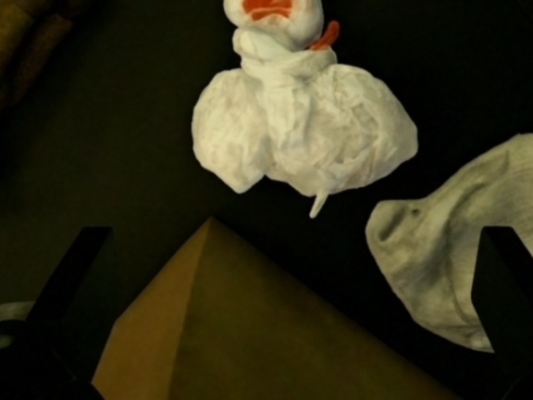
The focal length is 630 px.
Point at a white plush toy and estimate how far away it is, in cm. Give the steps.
Location: (315, 143)
Edge pixels: (204, 167), (337, 63)
Size in the image = sqrt((337 - 204)**2 + (167 - 63)**2) = 169 px
True size ~ 11.7 cm
Distance from the camera = focal length * true size / size in the image = 630 * 11.7 / 169 = 43.6 cm
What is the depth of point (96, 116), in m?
0.466
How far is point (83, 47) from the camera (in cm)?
44.4
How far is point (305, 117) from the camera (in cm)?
39.5
